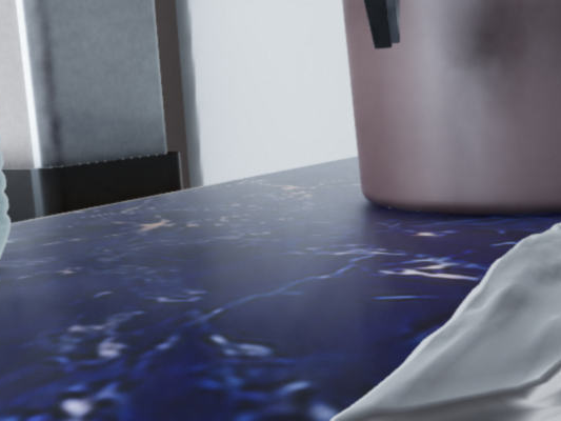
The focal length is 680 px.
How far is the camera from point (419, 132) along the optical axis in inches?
13.10

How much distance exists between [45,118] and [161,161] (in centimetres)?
12.0

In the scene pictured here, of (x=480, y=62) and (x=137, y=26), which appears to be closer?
(x=480, y=62)

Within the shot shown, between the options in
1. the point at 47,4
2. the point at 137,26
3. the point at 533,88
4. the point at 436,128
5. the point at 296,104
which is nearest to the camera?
the point at 533,88

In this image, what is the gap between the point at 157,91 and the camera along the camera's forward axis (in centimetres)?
62.8

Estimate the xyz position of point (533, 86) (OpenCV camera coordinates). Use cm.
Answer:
(11.4, -5.6, 30.5)

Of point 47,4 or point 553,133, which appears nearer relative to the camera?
point 553,133

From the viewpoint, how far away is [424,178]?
1.102 feet

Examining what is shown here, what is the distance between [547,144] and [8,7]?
409mm

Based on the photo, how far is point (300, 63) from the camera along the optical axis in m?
2.304

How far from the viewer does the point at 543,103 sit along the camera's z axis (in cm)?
30.6

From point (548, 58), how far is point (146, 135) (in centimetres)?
39.7

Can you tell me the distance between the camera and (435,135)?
0.327 metres

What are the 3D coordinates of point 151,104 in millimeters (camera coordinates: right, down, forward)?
(-117, -96, 621)

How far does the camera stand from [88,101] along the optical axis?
561mm

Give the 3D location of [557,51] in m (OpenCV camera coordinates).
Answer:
(0.123, -0.071, 0.301)

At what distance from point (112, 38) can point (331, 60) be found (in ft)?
5.659

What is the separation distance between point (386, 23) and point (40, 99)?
356 mm

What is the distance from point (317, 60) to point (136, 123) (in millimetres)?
1733

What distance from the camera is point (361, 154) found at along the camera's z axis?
0.383 m

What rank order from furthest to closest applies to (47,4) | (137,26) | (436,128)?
(137,26) → (47,4) → (436,128)

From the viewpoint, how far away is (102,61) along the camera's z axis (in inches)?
22.52

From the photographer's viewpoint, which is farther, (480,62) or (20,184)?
(20,184)
